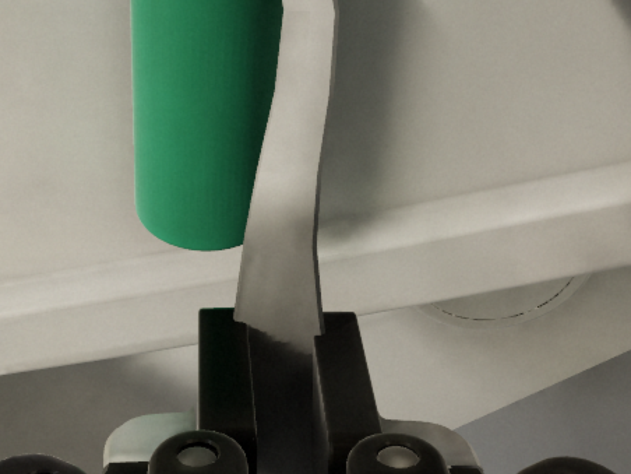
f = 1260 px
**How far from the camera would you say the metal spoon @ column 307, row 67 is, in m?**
Around 0.176 m.

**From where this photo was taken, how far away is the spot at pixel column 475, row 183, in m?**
Around 0.273 m.

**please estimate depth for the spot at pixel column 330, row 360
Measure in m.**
Around 0.178 m.

